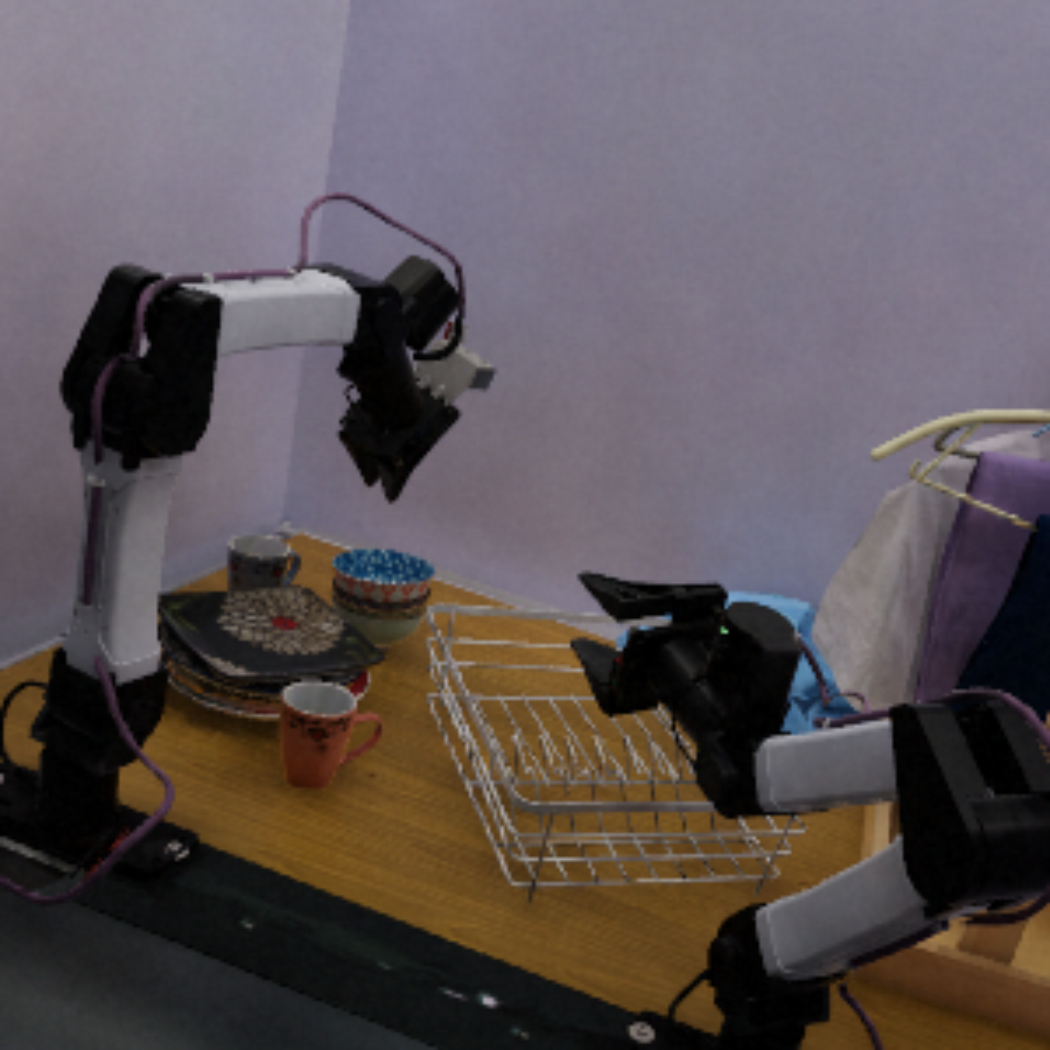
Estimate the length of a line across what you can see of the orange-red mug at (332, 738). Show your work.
Real span ≈ 8.8 cm
Edges: (332, 686), (332, 777)
Apparent span = 777 − 686 = 91 px
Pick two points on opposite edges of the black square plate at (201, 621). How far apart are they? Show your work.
Real span ≈ 19.0 cm
Edges: (179, 640), (356, 629)
Apparent span = √((356 − 179)² + (640 − 629)²) = 177 px
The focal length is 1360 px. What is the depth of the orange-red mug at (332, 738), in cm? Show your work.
Depth = focal length × real span ÷ apparent span = 1360 × 8.8 ÷ 91 = 131.5 cm
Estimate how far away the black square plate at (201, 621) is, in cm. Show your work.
Depth = focal length × real span ÷ apparent span = 1360 × 19.0 ÷ 177 = 146.0 cm
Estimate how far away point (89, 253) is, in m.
1.39
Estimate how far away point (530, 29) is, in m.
1.65
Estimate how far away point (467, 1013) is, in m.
1.07
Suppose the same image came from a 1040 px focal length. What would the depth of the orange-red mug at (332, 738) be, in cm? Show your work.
Depth = focal length × real span ÷ apparent span = 1040 × 8.8 ÷ 91 = 100.6 cm
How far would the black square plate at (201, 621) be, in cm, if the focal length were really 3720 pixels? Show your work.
Depth = focal length × real span ÷ apparent span = 3720 × 19.0 ÷ 177 = 399.3 cm
